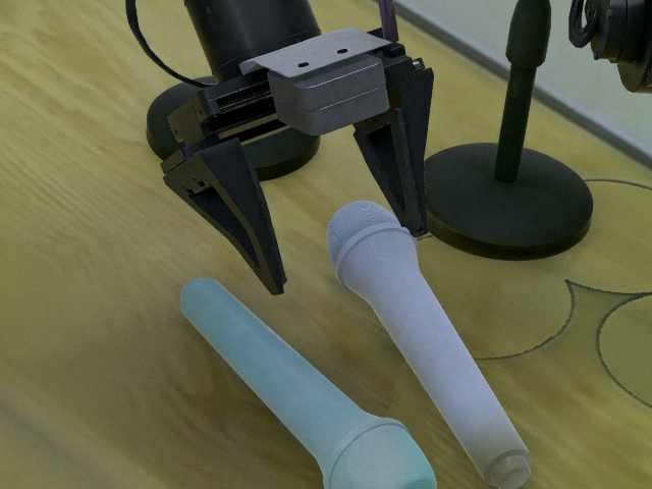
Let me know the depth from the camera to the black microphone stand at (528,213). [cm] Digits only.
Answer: 101.9
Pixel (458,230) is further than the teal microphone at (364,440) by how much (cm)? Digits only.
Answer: 21.0
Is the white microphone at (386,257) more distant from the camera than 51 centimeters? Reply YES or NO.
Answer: YES
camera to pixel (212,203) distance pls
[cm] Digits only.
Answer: 80.5
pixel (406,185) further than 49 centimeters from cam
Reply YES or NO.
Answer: YES
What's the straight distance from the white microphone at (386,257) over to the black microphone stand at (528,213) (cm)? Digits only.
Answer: 12.8
